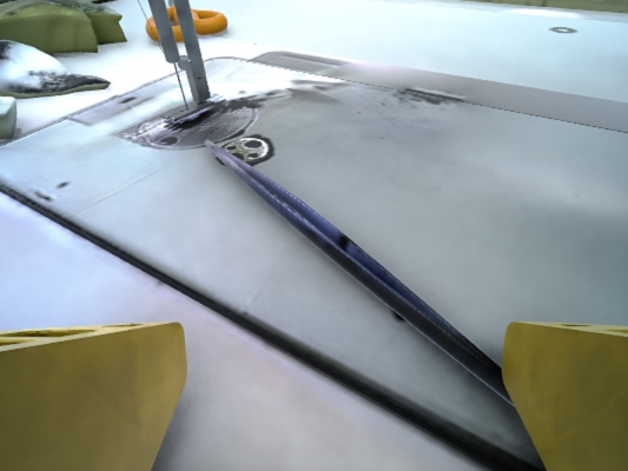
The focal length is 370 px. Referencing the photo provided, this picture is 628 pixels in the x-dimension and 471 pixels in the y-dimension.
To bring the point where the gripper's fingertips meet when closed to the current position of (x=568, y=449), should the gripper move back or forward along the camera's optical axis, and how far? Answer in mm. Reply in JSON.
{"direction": "back", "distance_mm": 22}

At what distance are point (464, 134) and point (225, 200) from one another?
12.0cm

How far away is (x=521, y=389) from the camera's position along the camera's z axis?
2.96 inches

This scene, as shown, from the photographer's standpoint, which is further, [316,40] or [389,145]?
[316,40]

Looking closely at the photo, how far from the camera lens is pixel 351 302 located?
4.34 inches

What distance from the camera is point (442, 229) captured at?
0.433 ft

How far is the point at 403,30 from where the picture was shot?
0.329m

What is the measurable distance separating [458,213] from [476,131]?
0.228 ft

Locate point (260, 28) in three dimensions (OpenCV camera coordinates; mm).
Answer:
(-49, -193, 350)

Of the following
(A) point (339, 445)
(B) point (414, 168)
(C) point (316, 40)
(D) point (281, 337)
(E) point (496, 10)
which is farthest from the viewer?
(E) point (496, 10)

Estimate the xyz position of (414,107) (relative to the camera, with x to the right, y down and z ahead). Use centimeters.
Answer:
(5.6, -7.2, 20.7)

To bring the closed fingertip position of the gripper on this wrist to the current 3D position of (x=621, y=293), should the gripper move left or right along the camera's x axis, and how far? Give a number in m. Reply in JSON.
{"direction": "right", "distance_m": 0.084}

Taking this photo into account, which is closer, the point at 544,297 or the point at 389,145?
the point at 544,297

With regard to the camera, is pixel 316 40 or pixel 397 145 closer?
pixel 397 145

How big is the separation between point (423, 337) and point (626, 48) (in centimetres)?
31.0

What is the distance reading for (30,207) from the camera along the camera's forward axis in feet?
0.506

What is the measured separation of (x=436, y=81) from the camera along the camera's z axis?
0.236 meters

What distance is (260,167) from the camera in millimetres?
168

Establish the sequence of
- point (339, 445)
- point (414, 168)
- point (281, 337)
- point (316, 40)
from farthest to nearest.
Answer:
point (316, 40) > point (414, 168) > point (281, 337) > point (339, 445)

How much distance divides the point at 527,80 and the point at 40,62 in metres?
0.327

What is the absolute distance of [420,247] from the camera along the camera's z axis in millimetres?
125

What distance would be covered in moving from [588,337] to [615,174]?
0.435 feet

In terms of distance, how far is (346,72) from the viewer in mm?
255

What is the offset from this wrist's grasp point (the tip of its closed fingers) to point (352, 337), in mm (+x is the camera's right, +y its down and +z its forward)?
(4, 2, 18)

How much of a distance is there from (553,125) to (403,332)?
15.2 cm

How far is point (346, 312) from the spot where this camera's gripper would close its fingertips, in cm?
2.5

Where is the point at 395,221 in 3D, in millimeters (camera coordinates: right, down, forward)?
(30, -5, 136)
